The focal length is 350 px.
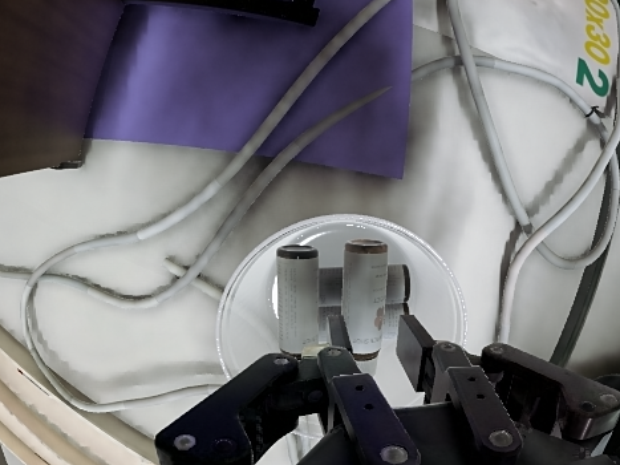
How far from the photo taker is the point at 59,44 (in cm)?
13.9

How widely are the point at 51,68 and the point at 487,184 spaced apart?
0.890 feet

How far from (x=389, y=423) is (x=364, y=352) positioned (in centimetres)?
11.1

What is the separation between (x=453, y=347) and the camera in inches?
4.66

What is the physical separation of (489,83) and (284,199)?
0.158 metres

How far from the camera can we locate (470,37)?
0.193 metres

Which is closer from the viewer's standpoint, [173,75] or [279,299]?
[279,299]

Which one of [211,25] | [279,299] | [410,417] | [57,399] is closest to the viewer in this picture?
[410,417]

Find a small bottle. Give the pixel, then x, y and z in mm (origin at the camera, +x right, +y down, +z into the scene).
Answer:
[296,307], at (-7, 39, 181)

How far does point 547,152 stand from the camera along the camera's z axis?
0.654 feet

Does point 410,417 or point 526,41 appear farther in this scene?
point 526,41

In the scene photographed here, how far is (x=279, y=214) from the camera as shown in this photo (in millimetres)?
224

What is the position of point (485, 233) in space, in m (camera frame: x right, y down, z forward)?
(0.115, 0.000, 0.212)

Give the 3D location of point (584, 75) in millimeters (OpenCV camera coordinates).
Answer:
(199, -113, 182)

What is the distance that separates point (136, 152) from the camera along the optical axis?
0.228 meters

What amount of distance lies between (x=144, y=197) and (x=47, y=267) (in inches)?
4.58

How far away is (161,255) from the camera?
0.776 feet

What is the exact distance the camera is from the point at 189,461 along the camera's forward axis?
6.2 cm
